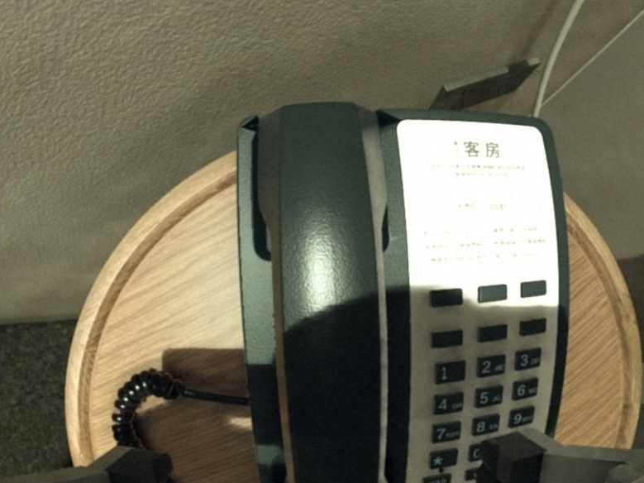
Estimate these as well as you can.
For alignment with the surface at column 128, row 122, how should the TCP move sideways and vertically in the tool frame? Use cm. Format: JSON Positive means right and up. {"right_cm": -12.4, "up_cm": 15.2}
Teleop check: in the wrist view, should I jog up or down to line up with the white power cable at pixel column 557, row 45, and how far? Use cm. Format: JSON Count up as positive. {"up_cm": 25.1}
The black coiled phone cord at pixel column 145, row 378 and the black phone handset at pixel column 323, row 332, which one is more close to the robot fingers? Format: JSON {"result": "black phone handset"}
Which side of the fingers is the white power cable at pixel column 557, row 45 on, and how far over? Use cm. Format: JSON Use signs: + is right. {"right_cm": 21.0}
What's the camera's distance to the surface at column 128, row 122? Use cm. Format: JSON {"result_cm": 20.0}
